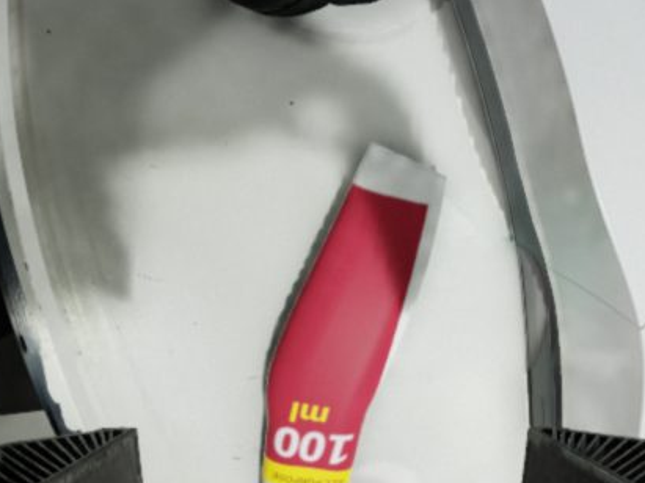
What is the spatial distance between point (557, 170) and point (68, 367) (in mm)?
228

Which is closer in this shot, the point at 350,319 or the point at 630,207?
the point at 630,207

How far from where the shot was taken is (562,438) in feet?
0.284

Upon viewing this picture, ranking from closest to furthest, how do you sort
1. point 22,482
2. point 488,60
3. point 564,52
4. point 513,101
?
1. point 22,482
2. point 564,52
3. point 513,101
4. point 488,60

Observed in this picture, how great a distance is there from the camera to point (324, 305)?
0.175 meters

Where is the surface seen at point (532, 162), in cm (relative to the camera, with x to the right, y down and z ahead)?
(7.7, -2.9, 14.1)

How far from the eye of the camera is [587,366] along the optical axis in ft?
0.518

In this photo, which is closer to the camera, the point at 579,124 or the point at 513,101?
the point at 579,124

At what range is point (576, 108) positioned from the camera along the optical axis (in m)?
0.110

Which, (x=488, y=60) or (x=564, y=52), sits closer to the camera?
(x=564, y=52)

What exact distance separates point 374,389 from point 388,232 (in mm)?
71

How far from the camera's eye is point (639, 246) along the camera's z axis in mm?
115

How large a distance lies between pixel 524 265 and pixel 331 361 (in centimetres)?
10.4

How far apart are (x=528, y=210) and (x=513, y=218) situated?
11mm

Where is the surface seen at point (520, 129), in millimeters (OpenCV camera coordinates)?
(73, -41, 142)

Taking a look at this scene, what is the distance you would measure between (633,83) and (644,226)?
4.8 cm

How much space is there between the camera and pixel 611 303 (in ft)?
0.429

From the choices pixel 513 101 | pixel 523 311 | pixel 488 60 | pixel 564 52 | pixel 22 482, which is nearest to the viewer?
pixel 22 482

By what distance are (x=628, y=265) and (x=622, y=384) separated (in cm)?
5.6

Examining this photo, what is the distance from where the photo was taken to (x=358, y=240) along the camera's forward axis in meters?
0.172

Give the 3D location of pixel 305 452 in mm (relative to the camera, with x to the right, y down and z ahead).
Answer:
(-8, 98, 182)

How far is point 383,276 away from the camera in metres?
0.174

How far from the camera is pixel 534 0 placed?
10.9 centimetres
